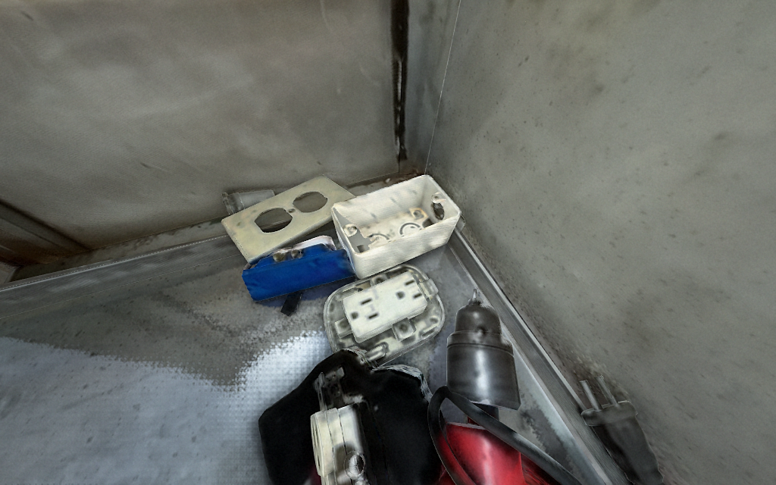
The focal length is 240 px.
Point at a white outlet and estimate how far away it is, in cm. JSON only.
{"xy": [386, 308], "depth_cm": 19.0}
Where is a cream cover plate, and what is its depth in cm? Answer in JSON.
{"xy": [244, 220], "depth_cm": 22.9}
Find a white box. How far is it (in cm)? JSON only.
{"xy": [392, 231], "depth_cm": 25.7}
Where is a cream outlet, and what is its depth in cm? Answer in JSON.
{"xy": [352, 449], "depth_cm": 13.0}
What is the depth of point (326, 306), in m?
0.205
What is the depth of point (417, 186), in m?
0.251
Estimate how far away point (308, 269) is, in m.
0.198
